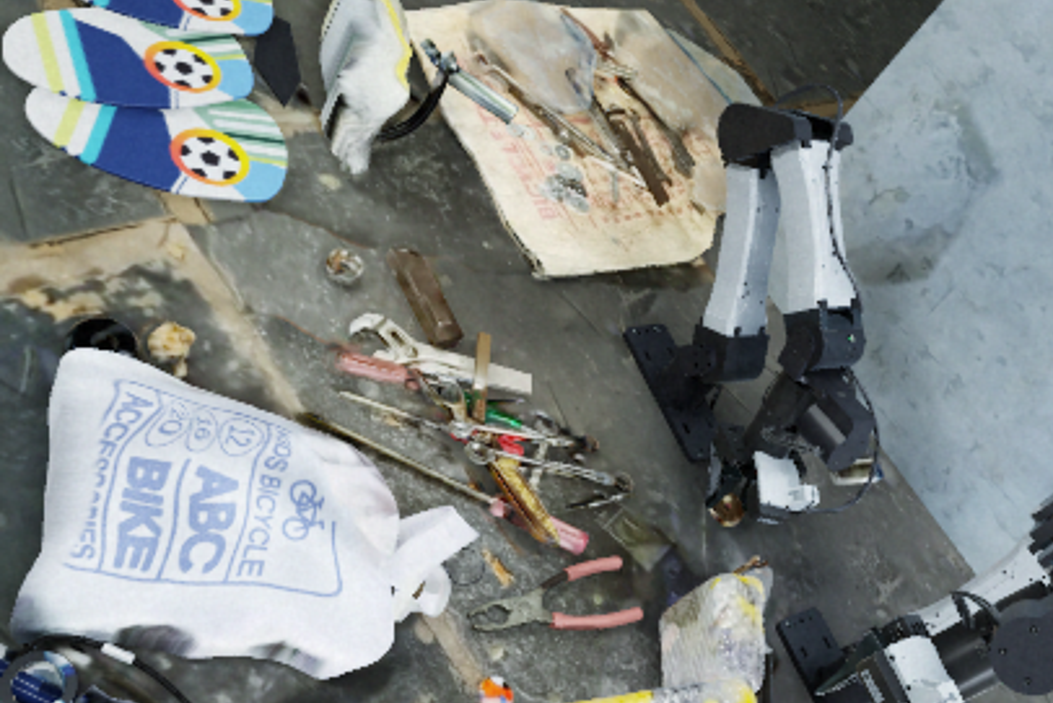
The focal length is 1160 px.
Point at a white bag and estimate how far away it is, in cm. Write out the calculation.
Location: (221, 571)
Edges: (44, 493), (440, 563)
Span in pixels = √((440 − 44)² + (563 − 493)²) = 402 px
Physical span ≈ 34.2 cm
Distance from the camera = focal length × physical span ÷ span in pixels = 1160 × 34.2 ÷ 402 = 98.7 cm
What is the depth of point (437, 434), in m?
1.265
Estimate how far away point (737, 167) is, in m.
1.314
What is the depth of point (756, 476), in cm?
133.1
